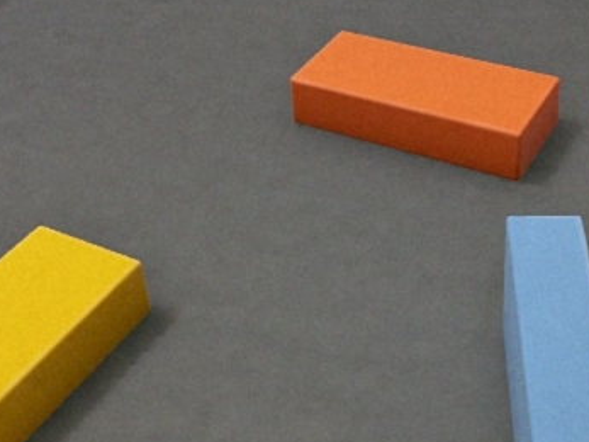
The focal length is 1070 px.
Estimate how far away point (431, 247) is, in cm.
23.9
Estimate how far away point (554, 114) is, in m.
0.271
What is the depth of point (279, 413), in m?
0.201
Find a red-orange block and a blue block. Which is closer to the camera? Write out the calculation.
Red-orange block: pixel (338, 79), depth ≈ 27.5 cm
Blue block: pixel (540, 320), depth ≈ 17.8 cm
Compare the depths: 17.8 < 27.5
Answer: blue block
